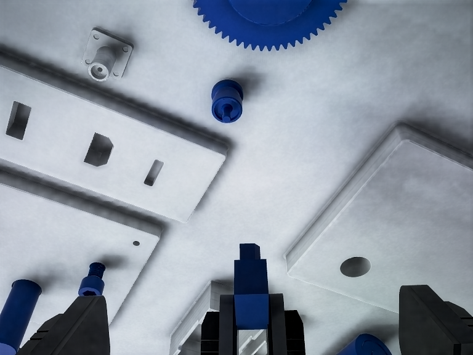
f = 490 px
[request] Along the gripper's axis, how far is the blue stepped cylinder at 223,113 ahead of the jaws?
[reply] 6.4 centimeters
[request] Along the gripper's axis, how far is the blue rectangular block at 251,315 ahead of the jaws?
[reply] 2.6 centimeters
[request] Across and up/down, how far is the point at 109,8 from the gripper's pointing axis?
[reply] left 5.6 centimeters, up 10.0 centimeters
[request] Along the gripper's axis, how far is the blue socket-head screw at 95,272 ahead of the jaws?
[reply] 11.8 centimeters
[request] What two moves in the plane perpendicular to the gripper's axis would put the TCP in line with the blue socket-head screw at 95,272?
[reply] left 8.6 centimeters, down 3.1 centimeters
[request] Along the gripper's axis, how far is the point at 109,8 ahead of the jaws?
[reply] 6.1 centimeters
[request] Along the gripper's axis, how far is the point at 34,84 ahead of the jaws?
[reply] 6.7 centimeters
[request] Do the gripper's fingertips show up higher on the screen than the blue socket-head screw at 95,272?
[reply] no
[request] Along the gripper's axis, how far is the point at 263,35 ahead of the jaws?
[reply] 5.6 centimeters
